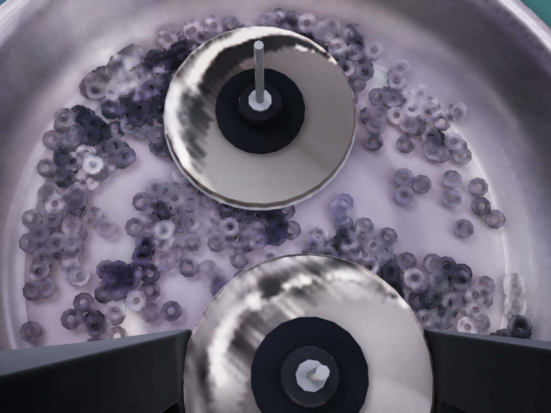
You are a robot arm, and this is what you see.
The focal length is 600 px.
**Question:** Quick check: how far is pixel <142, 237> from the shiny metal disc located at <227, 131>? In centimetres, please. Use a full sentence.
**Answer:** The vector from pixel <142, 237> to the shiny metal disc located at <227, 131> has a length of 2.7 centimetres.

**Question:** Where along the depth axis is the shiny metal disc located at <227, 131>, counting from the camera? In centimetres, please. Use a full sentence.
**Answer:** The z-distance from the camera to the shiny metal disc located at <227, 131> is 11.8 centimetres.

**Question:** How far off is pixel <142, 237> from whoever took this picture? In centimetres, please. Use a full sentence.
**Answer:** The distance from the camera to pixel <142, 237> is 11.9 centimetres.

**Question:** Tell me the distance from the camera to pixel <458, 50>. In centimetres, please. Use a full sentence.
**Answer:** The range from the camera to pixel <458, 50> is 12.2 centimetres.

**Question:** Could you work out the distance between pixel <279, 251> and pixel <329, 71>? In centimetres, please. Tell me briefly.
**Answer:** Straight-line distance, pixel <279, 251> to pixel <329, 71>: 3.8 centimetres.

